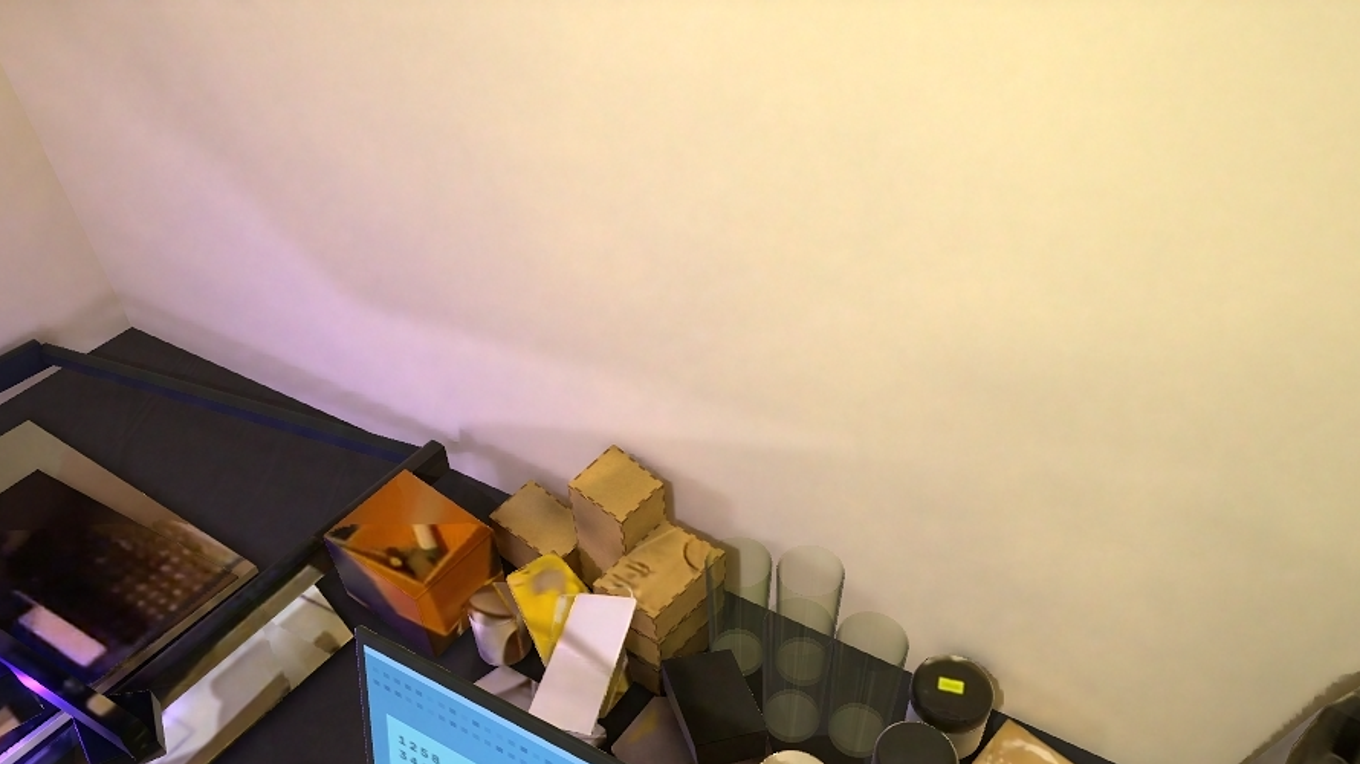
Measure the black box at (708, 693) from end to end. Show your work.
Real size ≈ 10.4 cm
Endpoints: (692, 654), (738, 762)
Size in pixels = √((738 - 692)² + (762 - 654)²) = 117 px
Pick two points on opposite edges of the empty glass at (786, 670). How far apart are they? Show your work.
Real size ≈ 5.6 cm
Endpoints: (762, 670), (827, 670)
Size in pixels = 827 - 762 = 65 px
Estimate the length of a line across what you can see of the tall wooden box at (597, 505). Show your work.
Real size ≈ 8.8 cm
Endpoints: (573, 479), (634, 545)
Size in pixels = √((634 - 573)² + (545 - 479)²) = 90 px
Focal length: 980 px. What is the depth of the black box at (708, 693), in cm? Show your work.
Depth = focal length · real size / size in pixels = 980 · 10.4 / 117 = 87.1 cm
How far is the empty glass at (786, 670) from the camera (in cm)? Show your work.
Depth = focal length · real size / size in pixels = 980 · 5.6 / 65 = 84.4 cm
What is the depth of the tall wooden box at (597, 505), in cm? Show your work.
Depth = focal length · real size / size in pixels = 980 · 8.8 / 90 = 95.8 cm
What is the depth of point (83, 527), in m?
1.105
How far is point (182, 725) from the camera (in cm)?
91.7
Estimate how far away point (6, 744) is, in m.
0.904
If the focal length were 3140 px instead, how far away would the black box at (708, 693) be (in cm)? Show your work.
Depth = focal length · real size / size in pixels = 3140 · 10.4 / 117 = 279.1 cm
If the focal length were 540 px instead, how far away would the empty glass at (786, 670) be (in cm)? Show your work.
Depth = focal length · real size / size in pixels = 540 · 5.6 / 65 = 46.5 cm
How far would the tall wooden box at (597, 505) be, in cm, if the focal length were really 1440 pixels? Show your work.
Depth = focal length · real size / size in pixels = 1440 · 8.8 / 90 = 140.8 cm
